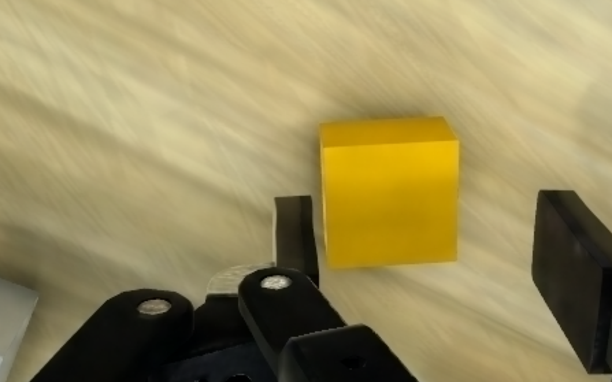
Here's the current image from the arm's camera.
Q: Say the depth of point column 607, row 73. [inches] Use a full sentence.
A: Relative to the camera, point column 607, row 73 sits at a depth of 8.1in.
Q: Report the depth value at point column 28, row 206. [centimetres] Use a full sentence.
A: Measured from the camera, point column 28, row 206 is 21.5cm away.
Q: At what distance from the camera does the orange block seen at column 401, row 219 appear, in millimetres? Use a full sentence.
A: The range from the camera to the orange block seen at column 401, row 219 is 193mm.
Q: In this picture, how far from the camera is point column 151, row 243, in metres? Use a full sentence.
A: The z-distance from the camera to point column 151, row 243 is 0.220m.
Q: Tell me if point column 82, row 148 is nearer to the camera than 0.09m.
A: Nope
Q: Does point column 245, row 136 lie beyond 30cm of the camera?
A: Nope
